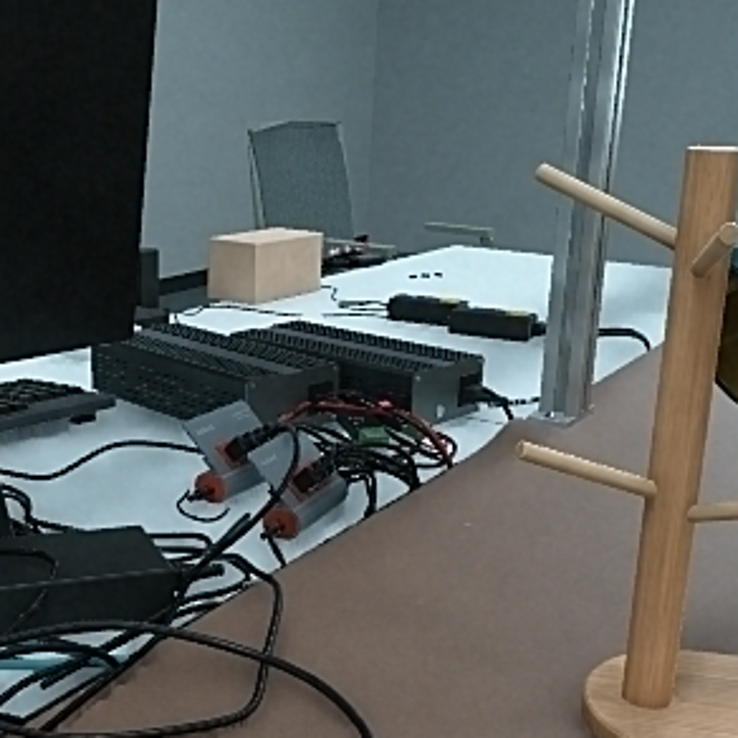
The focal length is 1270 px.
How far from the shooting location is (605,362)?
5.186ft

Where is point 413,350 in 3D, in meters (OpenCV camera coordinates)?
(0.044, -0.018, 1.305)

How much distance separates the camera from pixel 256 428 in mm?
1028

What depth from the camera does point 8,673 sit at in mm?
696

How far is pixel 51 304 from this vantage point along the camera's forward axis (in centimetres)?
98.4

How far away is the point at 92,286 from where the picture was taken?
1.016 metres

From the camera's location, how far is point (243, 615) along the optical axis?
2.516 ft

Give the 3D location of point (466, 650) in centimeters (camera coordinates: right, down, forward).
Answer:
(5.7, 16.5, 73.7)

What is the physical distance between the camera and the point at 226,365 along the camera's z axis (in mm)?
1200

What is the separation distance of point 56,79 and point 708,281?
0.526 m

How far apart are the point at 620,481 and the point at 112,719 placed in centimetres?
28.1

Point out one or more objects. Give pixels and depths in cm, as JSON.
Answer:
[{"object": "light brown box", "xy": [286, 256], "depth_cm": 189.7}]

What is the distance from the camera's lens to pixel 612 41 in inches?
45.88
